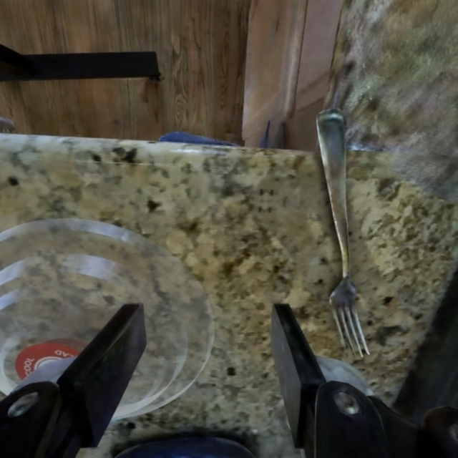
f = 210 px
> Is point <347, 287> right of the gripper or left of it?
right
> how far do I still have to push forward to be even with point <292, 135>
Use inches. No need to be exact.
11 inches
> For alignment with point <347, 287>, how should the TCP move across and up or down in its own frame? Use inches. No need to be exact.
right: 4 inches; down: 1 inch
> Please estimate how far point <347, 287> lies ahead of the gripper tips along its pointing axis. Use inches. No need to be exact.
3 inches
